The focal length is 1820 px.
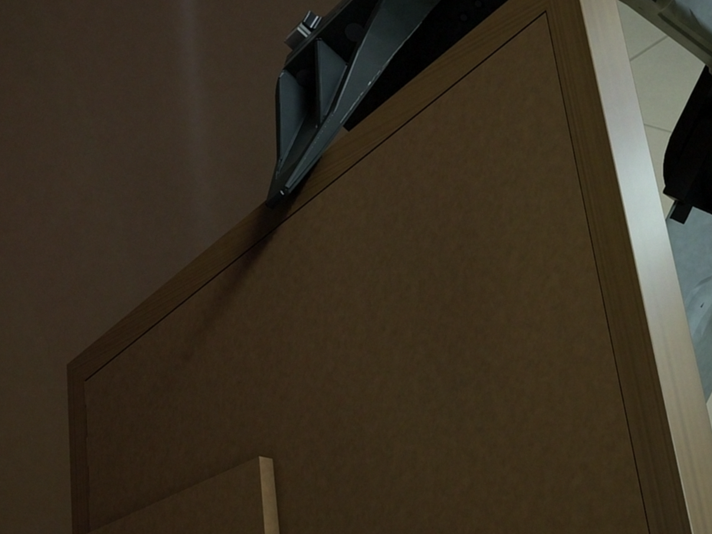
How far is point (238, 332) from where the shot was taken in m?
0.69

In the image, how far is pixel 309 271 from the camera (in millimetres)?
662

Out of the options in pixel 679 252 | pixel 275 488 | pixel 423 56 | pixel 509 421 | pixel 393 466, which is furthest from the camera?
pixel 679 252

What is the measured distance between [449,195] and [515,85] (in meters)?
0.04

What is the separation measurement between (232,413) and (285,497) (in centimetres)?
5.2

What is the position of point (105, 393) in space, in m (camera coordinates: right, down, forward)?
(-0.105, 0.053, 0.765)

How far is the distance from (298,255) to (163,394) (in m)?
0.10

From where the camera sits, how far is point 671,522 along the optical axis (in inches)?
19.44

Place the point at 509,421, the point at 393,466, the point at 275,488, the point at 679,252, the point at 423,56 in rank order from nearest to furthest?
the point at 509,421
the point at 393,466
the point at 275,488
the point at 423,56
the point at 679,252

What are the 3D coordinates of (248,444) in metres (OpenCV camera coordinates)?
(-0.039, 0.065, 0.669)

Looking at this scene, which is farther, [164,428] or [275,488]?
[164,428]

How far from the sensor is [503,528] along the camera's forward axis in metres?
0.55

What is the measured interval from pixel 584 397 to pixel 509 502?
0.137ft

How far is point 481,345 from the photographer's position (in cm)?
57.5

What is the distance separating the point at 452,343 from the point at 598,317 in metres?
0.07

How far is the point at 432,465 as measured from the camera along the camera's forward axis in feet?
1.91

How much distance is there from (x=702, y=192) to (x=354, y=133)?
0.41 meters

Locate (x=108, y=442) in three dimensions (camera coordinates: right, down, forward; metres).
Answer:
(-0.102, 0.073, 0.753)

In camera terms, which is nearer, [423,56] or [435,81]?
[435,81]

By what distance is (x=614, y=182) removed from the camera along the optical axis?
542 millimetres

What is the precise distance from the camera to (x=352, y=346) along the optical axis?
631 mm

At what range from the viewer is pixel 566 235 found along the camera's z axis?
21.84 inches

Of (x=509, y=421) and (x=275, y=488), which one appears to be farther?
(x=275, y=488)
